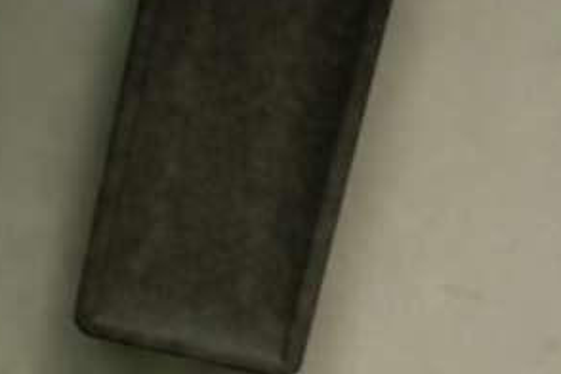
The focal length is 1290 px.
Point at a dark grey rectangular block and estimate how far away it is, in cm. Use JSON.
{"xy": [222, 287], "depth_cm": 26.4}
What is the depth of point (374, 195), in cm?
28.9
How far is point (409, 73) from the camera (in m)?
0.28
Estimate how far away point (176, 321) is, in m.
0.27
